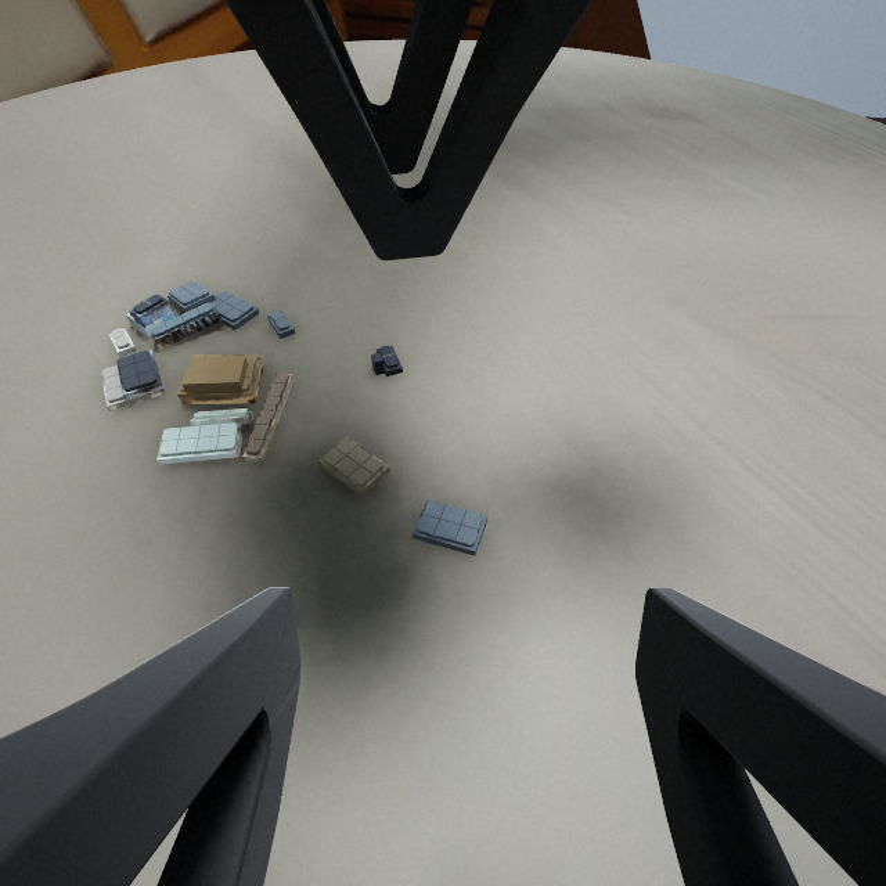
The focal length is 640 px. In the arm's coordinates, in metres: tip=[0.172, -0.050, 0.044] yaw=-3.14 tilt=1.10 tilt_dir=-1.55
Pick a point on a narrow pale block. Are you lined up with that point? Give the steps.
Narrow pale block: at (242, 413)
Going straight down, the gripper lands at: (465, 812)
Offset right in the picture ≈ -0.089 m
Offset up in the picture ≈ 0.143 m
Picture right, in the arm's axes = (cos(yaw), sin(yaw)) = (cos(-3.14), sin(-3.14)) = (-1.000, -0.002)
Picture up, in the arm's axes = (-sin(yaw), cos(yaw)) = (0.002, -1.000)
Move = offset right × picture right + offset up × picture up = -0.089 × (-1.000, -0.002) + 0.143 × (0.002, -1.000) = (0.089, -0.143) m
Target = tip + move = (0.172, -0.050) + (0.089, -0.143) = (0.261, -0.193) m
Length of the move = √(0.089² + (-0.143)²) = 0.168 m
Lined up (within 0.02 m)? 0.168 ≥ 0.02, so no
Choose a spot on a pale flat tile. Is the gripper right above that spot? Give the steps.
Pale flat tile: at (176, 442)
Going straight down, the gripper lands at: (465, 812)
Offset right in the picture ≈ -0.114 m
Offset up in the picture ≈ 0.129 m
Picture right, in the arm's axes = (cos(yaw), sin(yaw)) = (cos(-3.14), sin(-3.14)) = (-1.000, -0.002)
Picture up, in the arm's axes = (-sin(yaw), cos(yaw)) = (0.002, -1.000)
Move = offset right × picture right + offset up × picture up = -0.114 × (-1.000, -0.002) + 0.129 × (0.002, -1.000) = (0.114, -0.129) m
Target = tip + move = (0.172, -0.050) + (0.114, -0.129) = (0.286, -0.179) m
Length of the move = √(0.114² + (-0.129)²) = 0.172 m
Lined up (within 0.02 m)? 0.172 ≥ 0.02, so no
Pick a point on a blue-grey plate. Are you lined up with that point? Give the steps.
Blue-grey plate: at (464, 523)
Going straight down, the gripper lands at: (465, 812)
Offset right in the picture ≈ 0.001 m
Offset up in the picture ≈ 0.090 m
Picture right, in the arm's axes = (cos(yaw), sin(yaw)) = (cos(-3.14), sin(-3.14)) = (-1.000, -0.002)
Picture up, in the arm's axes = (-sin(yaw), cos(yaw)) = (0.002, -1.000)
Move = offset right × picture right + offset up × picture up = 0.001 × (-1.000, -0.002) + 0.090 × (0.002, -1.000) = (-0.001, -0.090) m
Target = tip + move = (0.172, -0.050) + (-0.001, -0.090) = (0.171, -0.140) m
Length of the move = √((-0.001)² + (-0.090)²) = 0.090 m
Lined up (within 0.02 m)? 0.090 ≥ 0.02, so no
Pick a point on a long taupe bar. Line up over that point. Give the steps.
Long taupe bar: at (269, 416)
Going straight down, the gripper lands at: (465, 812)
Offset right in the picture ≈ -0.079 m
Offset up in the picture ≈ 0.144 m
Picture right, in the arm's axes = (cos(yaw), sin(yaw)) = (cos(-3.14), sin(-3.14)) = (-1.000, -0.002)
Picture up, in the arm's axes = (-sin(yaw), cos(yaw)) = (0.002, -1.000)
Move = offset right × picture right + offset up × picture up = -0.079 × (-1.000, -0.002) + 0.144 × (0.002, -1.000) = (0.079, -0.144) m
Target = tip + move = (0.172, -0.050) + (0.079, -0.144) = (0.251, -0.194) m
Length of the move = √(0.079² + (-0.144)²) = 0.164 m
Lined up already (within 0.02 m)? 0.164 ≥ 0.02, so no
